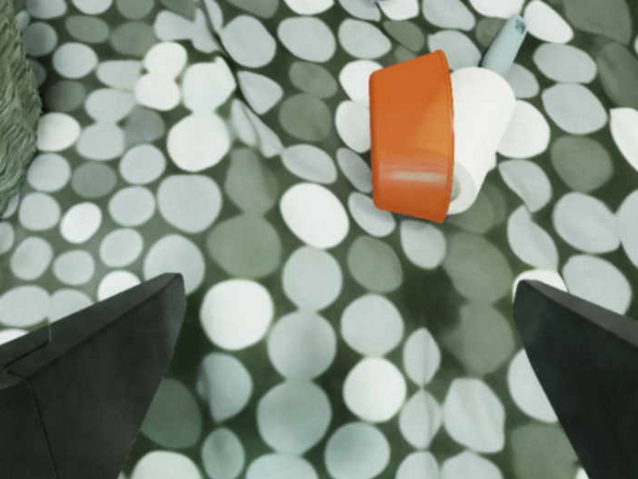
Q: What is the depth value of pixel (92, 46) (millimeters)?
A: 326 mm.
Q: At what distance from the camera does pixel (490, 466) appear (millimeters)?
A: 314 mm.
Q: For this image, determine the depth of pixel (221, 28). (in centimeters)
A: 35.5 cm.
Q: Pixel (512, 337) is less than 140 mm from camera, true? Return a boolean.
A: False
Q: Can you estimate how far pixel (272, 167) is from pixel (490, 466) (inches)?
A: 10.2 in.
